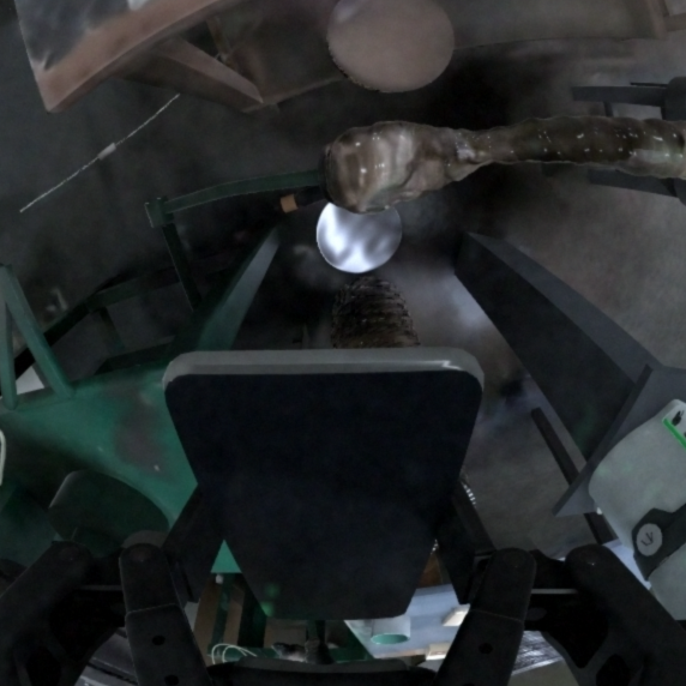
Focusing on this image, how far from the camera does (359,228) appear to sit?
97.8 cm

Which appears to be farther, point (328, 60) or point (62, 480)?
point (328, 60)

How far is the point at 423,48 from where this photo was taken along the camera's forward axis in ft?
1.679

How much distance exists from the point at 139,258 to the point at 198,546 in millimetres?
1129

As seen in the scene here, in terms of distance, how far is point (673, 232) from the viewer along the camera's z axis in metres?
0.942

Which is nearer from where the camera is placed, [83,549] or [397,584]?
[83,549]

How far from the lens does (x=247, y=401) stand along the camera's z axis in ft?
0.257

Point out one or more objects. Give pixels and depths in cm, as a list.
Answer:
- lumpy brown rod (373, 176): 42.2 cm
- beige disc (413, 32): 49.6 cm

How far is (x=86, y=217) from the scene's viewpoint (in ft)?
3.033

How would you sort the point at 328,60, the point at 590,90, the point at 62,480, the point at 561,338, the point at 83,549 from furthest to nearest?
1. the point at 590,90
2. the point at 328,60
3. the point at 561,338
4. the point at 62,480
5. the point at 83,549

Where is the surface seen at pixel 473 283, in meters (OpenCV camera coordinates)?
(0.328, -0.148, 0.888)

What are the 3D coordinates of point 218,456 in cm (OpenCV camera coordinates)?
(-3.1, 2.9, 8.8)

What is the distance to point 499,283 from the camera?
743mm

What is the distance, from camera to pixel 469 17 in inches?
20.27

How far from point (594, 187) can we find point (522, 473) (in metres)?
1.251

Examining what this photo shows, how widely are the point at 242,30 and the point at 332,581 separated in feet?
2.756

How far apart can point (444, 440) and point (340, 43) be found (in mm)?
698

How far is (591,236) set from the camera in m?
0.974
